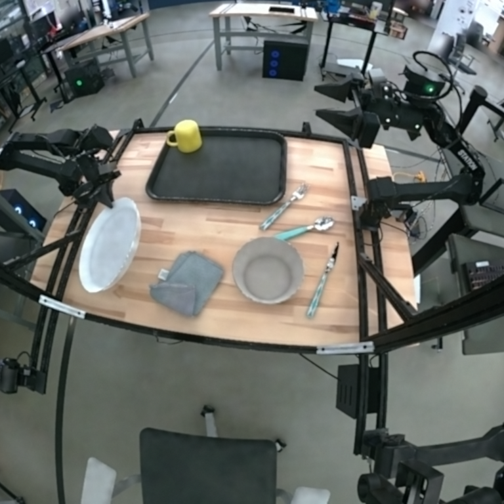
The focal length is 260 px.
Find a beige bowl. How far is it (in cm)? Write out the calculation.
Pixel: (266, 282)
Edges: (232, 270), (304, 270)
Size in the image = 304 - 232 = 72 px
Physical size: about 16.9 cm
Distance = focal length * physical size / size in the image = 260 * 16.9 / 72 = 61.0 cm
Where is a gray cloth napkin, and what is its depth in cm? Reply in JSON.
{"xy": [182, 282], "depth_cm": 62.9}
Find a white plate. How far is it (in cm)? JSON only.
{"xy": [104, 261], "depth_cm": 57.4}
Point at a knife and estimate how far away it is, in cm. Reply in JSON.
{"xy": [316, 297], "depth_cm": 62.6}
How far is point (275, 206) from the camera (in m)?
0.750
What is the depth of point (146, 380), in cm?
122.7
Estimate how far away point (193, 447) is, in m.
0.665
